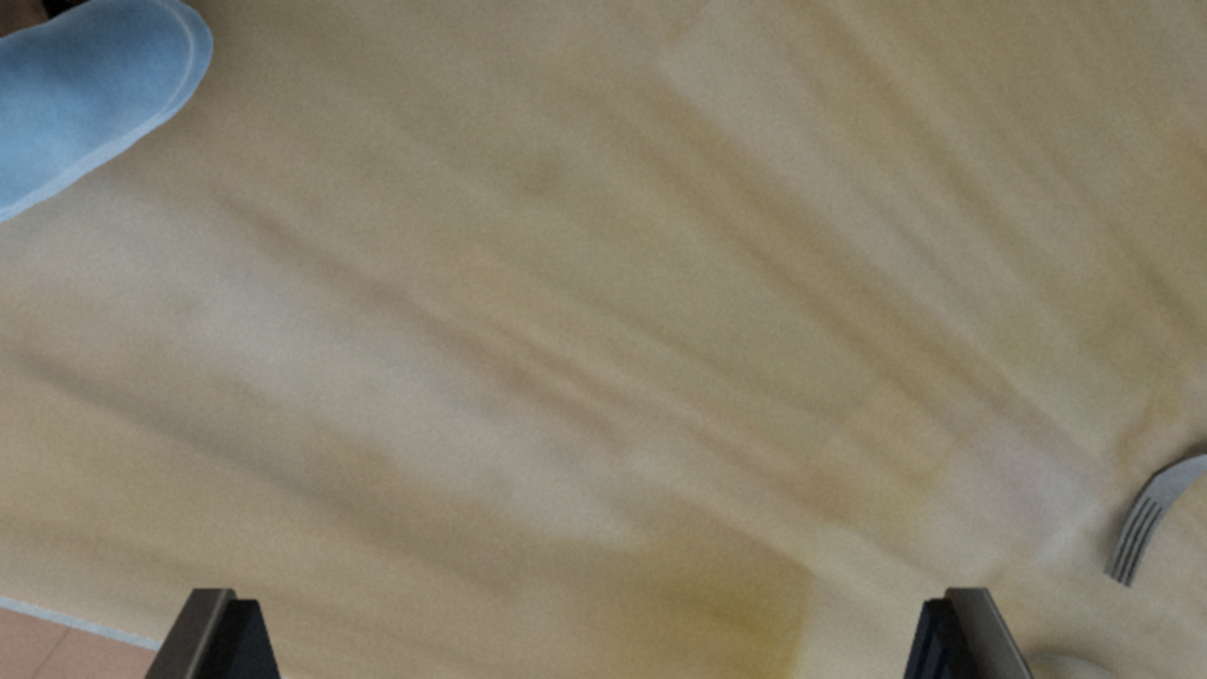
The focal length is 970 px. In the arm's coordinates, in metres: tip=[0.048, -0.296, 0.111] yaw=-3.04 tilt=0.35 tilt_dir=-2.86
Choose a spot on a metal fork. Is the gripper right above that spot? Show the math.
Metal fork: pixel (1158, 487)
Spot straight below the gripper: (407, 195)
Gap right in the image ≈ 0.298 m
Gap up in the image ≈ -0.169 m
Image right, in the arm's axes = (cos(yaw), sin(yaw)) = (cos(-3.04), sin(-3.04)) = (-0.995, -0.101)
Image up, in the arm's axes = (-sin(yaw), cos(yaw)) = (0.101, -0.995)
Move = gap right * image right + gap up * image up = 0.298 * (-0.995, -0.101) + (-0.169) * (0.101, -0.995) = (-0.314, 0.138) m
New position = tip + move = (0.048, -0.296) + (-0.314, 0.138) = (-0.266, -0.158) m
Length of the move = sqrt((-0.314)^2 + 0.138^2) = 0.343 m
Lined up (within 0.02 m)? 0.343 >= 0.02, so no
